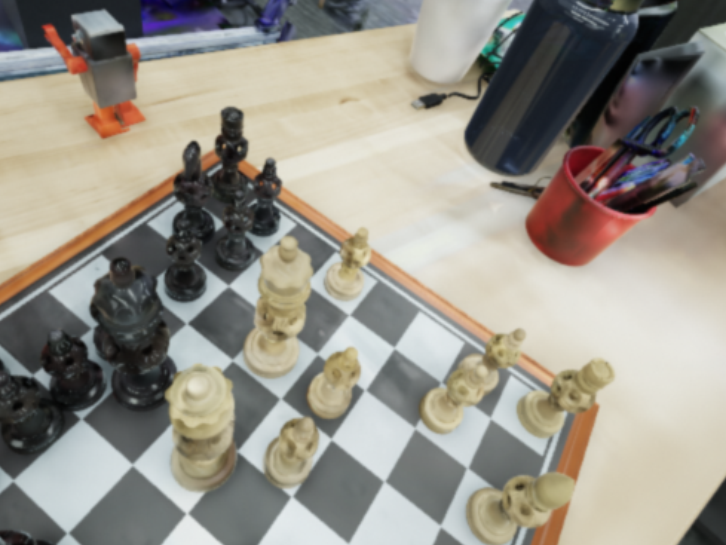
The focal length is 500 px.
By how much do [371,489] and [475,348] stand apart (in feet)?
0.424

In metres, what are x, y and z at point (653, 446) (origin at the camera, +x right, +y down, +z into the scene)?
(0.222, 0.132, 0.394)

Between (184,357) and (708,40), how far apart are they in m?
0.582

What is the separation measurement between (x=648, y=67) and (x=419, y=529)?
1.399ft

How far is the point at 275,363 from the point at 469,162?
0.329m

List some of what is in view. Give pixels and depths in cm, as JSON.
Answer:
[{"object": "tan pawn", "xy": [321, 398], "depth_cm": 31.2}, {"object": "cream queen", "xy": [204, 423], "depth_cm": 21.3}, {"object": "dark water bottle", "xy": [564, 33], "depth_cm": 40.4}]

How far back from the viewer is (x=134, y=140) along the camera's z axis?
432 millimetres

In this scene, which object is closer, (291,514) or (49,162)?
(291,514)

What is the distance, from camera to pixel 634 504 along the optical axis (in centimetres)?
36.3

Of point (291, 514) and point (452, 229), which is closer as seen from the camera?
point (291, 514)

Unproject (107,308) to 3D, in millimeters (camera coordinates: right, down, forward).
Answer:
(-110, 15, 214)

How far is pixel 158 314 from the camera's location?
23.5 cm

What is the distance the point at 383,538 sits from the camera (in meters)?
0.289

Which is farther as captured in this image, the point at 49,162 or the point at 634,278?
the point at 634,278

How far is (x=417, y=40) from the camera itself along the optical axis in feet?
1.895

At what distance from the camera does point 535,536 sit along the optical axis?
312 millimetres

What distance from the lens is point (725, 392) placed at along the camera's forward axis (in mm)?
443

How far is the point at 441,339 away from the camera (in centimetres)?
37.3
